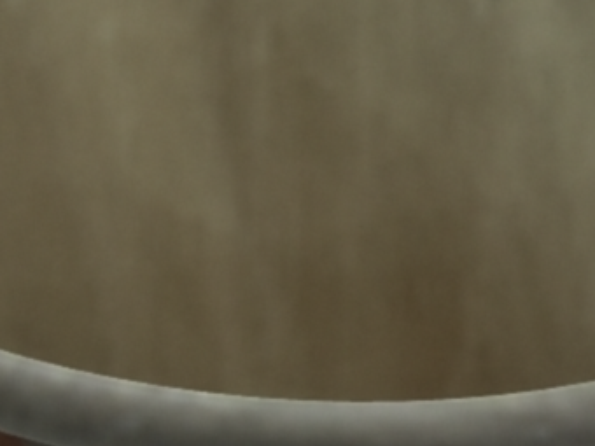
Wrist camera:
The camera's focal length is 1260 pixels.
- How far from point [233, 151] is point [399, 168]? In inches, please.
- 0.7 in
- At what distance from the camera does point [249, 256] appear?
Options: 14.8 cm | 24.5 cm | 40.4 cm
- 14.8 cm
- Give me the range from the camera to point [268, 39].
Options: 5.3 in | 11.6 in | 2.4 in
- 5.3 in
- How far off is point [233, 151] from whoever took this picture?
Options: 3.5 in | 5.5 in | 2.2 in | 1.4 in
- 5.5 in
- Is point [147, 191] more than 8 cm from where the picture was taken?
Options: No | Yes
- Yes
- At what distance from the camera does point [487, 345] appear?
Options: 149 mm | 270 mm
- 149 mm
